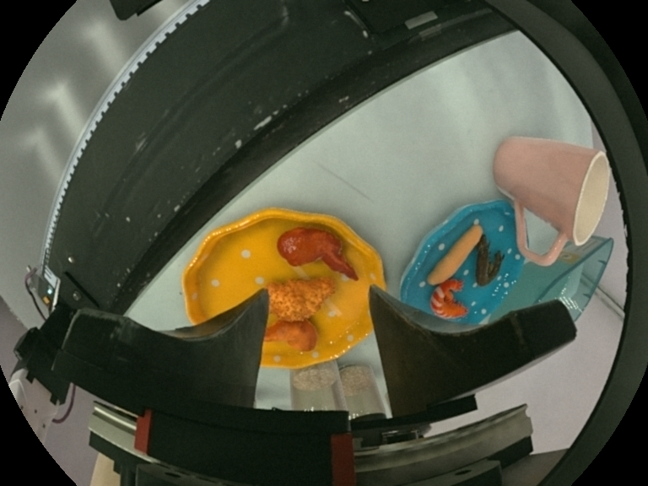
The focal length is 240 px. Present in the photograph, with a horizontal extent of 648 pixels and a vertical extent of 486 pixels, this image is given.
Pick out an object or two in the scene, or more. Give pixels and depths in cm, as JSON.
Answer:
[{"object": "dark brown shrimp", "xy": [487, 278], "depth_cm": 24.4}, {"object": "pink cup", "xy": [541, 186], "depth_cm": 13.4}, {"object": "pale orange sausage", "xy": [459, 248], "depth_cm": 21.6}]

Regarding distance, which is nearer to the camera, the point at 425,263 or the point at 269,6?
the point at 269,6

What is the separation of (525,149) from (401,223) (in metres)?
0.144

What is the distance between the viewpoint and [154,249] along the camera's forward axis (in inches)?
7.51

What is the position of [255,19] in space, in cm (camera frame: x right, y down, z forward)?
(-5.0, -16.3, 11.5)

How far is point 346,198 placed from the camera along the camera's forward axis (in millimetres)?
195

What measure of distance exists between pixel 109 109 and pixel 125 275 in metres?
0.168

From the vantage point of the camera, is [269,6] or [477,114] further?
[477,114]

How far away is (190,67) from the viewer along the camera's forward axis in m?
0.124

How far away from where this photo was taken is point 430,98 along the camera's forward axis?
16.1 centimetres

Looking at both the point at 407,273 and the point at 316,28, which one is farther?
the point at 407,273

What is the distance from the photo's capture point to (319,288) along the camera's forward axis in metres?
0.202

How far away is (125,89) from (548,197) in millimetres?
354

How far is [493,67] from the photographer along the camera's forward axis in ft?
0.482

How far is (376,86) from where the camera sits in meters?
0.165

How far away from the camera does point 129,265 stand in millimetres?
189

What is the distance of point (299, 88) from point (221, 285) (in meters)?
0.180

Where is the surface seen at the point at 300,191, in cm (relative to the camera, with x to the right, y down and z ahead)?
(-1.8, -4.1, 18.6)
